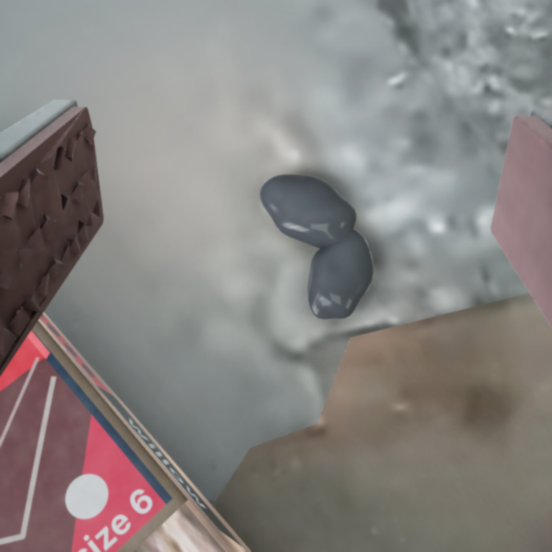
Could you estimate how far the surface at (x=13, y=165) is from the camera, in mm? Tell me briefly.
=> From the viewpoint of this photo, the surface at (x=13, y=165) is 68 millimeters away.
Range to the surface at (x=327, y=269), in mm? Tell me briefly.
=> Seen from the camera, the surface at (x=327, y=269) lies at a depth of 330 millimeters.
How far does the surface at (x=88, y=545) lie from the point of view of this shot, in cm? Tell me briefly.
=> The surface at (x=88, y=545) appears at a camera distance of 25.7 centimeters.
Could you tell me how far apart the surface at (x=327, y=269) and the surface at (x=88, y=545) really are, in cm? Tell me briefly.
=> As the crow flies, the surface at (x=327, y=269) to the surface at (x=88, y=545) is 17.6 centimeters.
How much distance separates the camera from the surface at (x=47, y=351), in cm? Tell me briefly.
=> Measured from the camera, the surface at (x=47, y=351) is 27.9 centimeters away.
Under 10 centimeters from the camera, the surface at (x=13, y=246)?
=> Yes
